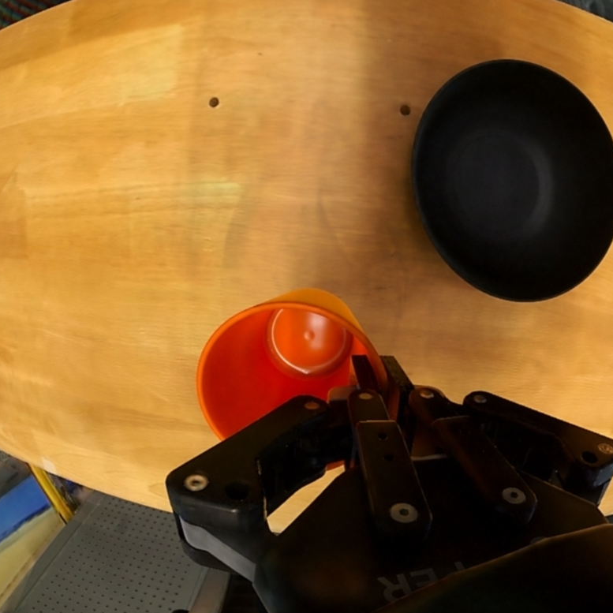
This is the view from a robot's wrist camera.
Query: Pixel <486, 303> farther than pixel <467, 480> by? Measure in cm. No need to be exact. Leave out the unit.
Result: 22
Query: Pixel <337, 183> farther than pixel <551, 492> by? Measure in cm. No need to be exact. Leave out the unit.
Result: 22
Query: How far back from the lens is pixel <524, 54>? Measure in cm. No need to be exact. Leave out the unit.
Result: 24
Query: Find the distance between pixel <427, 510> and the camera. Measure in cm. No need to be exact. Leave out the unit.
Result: 6
